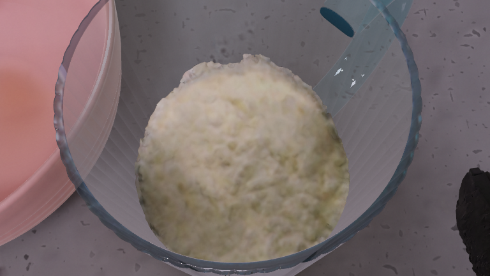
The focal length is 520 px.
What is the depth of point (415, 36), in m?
0.24
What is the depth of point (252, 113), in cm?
17.2
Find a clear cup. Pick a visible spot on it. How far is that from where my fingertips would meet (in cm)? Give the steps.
Where the fingertips would meet: pixel (216, 192), depth: about 9.5 cm
Clear cup: pixel (108, 99), depth: about 14.3 cm
Forward = object depth - fingertip depth = 14.3 - 9.5 = 4.8 cm
Right of the fingertips: about -3.2 cm
Down from the fingertips: about -2.1 cm
Total distance = sqrt(forward^2 + right^2 + down^2) = sqrt(4.8^2 + (-3.2)^2 + (-2.1)^2) = 6.1 cm
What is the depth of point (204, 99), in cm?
17.3
